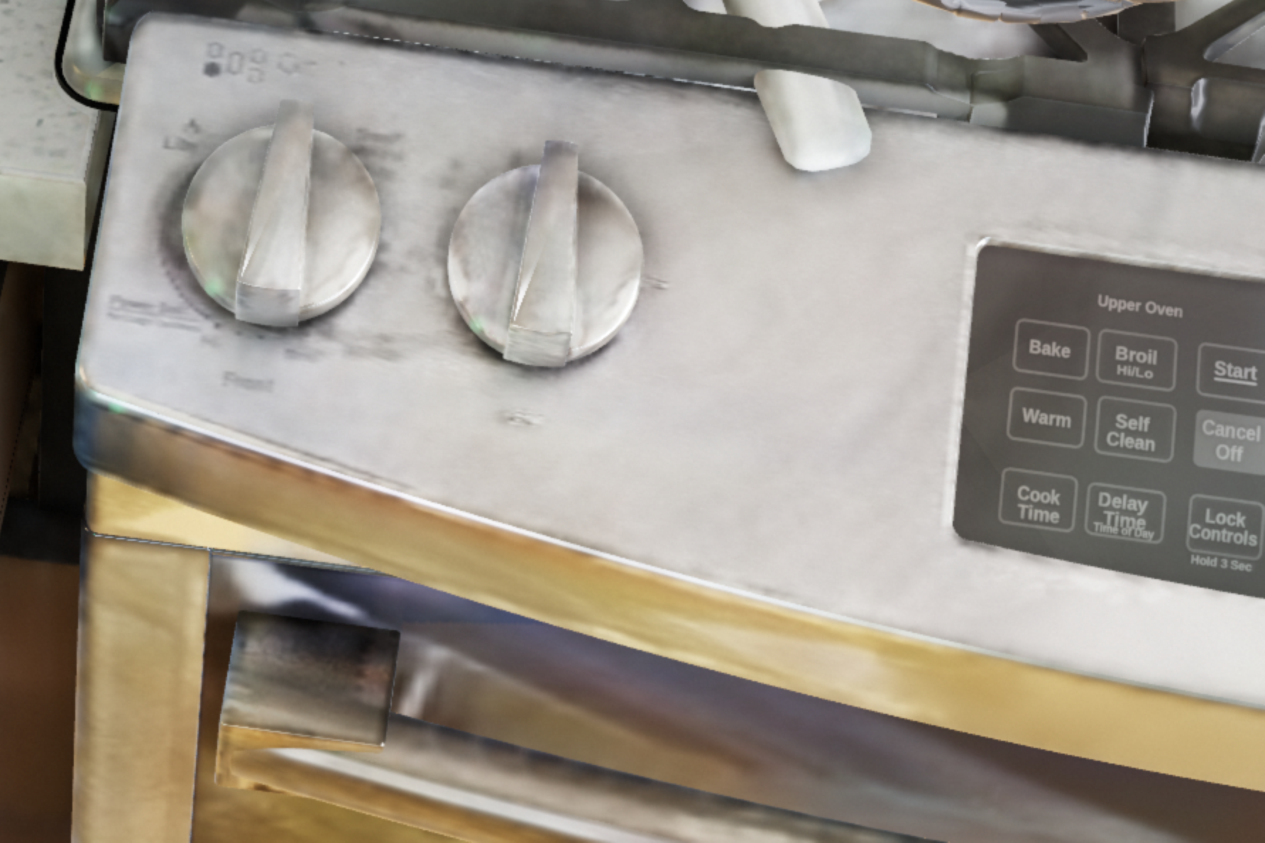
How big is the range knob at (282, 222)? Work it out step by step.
Physical size ≈ 5.3 cm
Edges: (202, 286), (360, 160)
Apparent size = √((360 − 202)² + (286 − 160)²) = 202 px
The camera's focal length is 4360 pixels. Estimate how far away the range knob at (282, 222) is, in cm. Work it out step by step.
Distance from the camera = focal length × physical size ÷ apparent size = 4360 × 5.3 ÷ 202 = 114.4 cm
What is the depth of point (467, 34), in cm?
115.9
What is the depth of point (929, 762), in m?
1.263
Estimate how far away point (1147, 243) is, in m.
1.154
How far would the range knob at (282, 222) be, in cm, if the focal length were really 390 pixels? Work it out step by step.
Distance from the camera = focal length × physical size ÷ apparent size = 390 × 5.3 ÷ 202 = 10.2 cm
